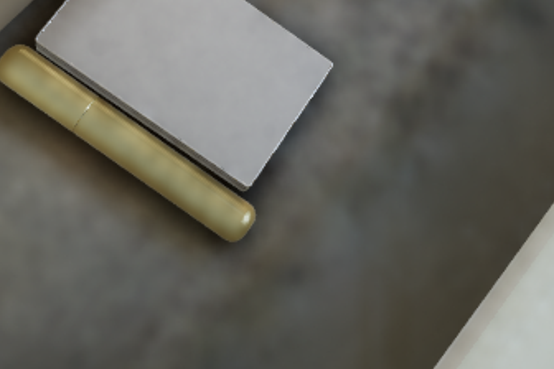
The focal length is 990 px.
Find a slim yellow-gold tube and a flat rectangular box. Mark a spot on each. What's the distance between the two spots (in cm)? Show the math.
Slim yellow-gold tube: at (114, 130), depth: about 38.6 cm
Flat rectangular box: at (182, 89), depth: about 40.2 cm
Difference in the image plane: about 2.9 cm
Depth difference = 40.2 - 38.6 = 1.6 cm
Total distance = sqrt(difference in the image plane^2 + depth difference^2) = sqrt(2.9^2 + 1.6^2) = 3.3 cm
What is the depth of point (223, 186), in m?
0.397
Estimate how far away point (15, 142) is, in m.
0.393
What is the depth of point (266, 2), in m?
0.434
